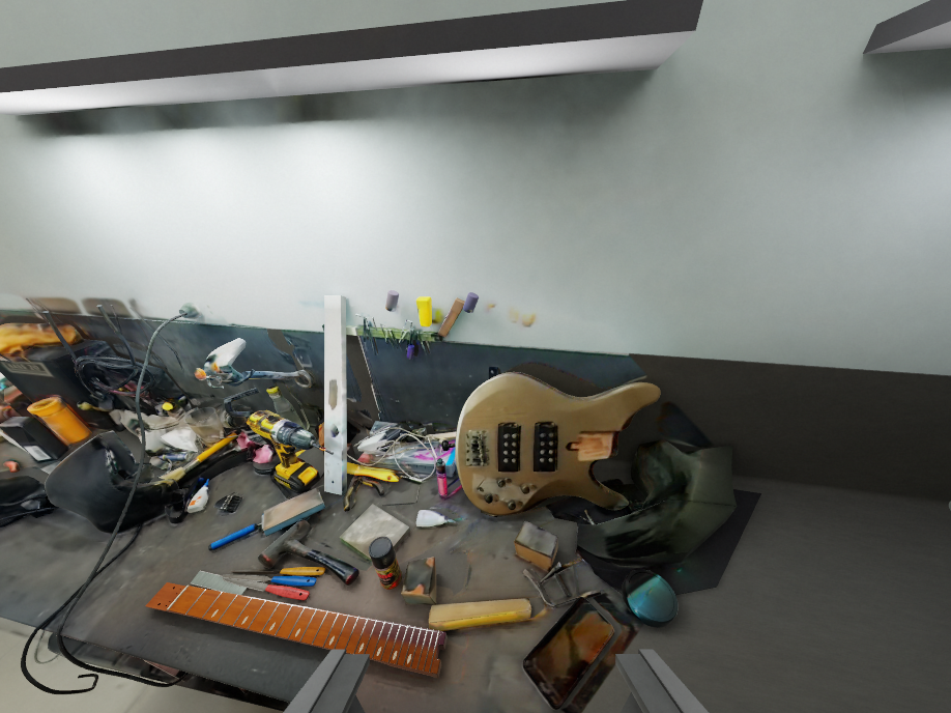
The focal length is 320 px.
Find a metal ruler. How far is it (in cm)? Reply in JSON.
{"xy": [337, 477], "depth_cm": 77.4}
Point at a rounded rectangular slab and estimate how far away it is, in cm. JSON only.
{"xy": [576, 634], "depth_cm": 53.6}
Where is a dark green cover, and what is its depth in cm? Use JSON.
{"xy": [670, 495], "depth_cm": 69.1}
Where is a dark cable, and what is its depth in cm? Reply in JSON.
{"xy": [60, 643], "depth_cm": 56.8}
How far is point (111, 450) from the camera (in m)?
0.764
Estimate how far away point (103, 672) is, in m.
0.597
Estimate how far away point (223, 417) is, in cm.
95.2
